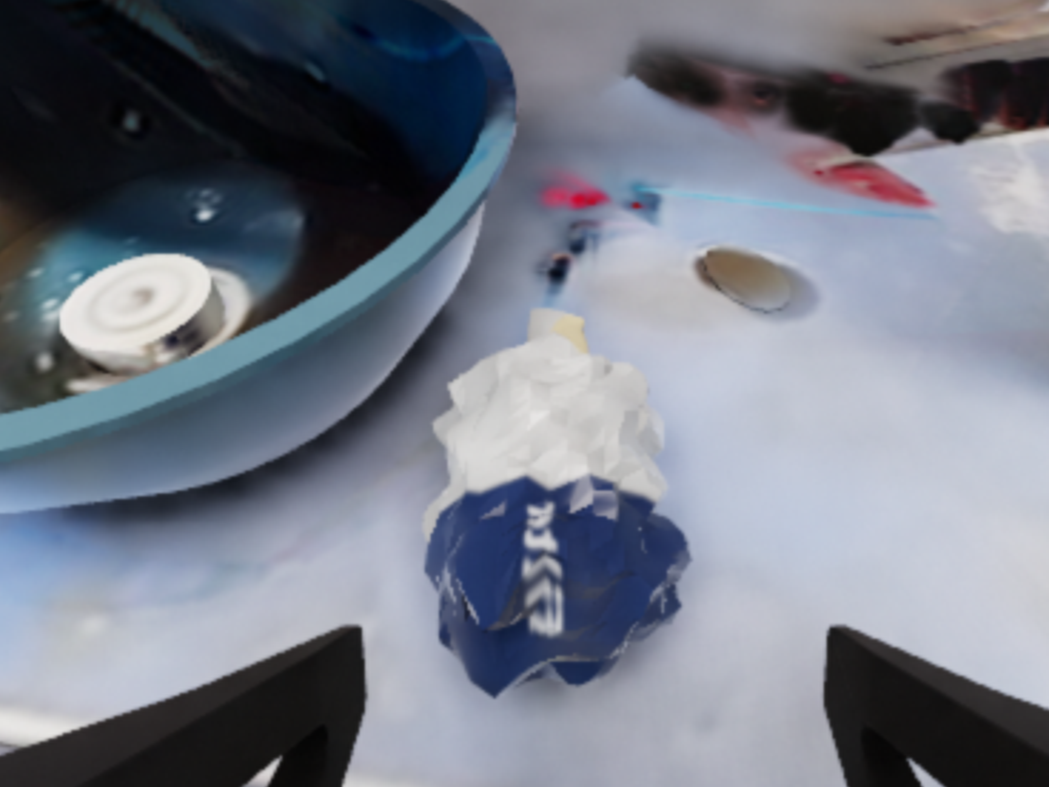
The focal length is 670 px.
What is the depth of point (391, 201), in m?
0.26
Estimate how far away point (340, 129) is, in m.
0.27
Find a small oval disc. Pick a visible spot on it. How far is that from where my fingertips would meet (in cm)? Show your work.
Where the fingertips would meet: at (595, 664), depth ≈ 10.6 cm
Small oval disc: at (753, 283), depth ≈ 24.6 cm
Forward = object depth - fingertip depth = 24.6 - 10.6 = 14.0 cm
Right of the fingertips ≈ 5.8 cm
Down from the fingertips ≈ -7.0 cm
Straight-line distance = √(forward² + right² + down²) = √(14.0² + 5.8² + (-7.0)²) = 16.7 cm
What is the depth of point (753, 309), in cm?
23.8
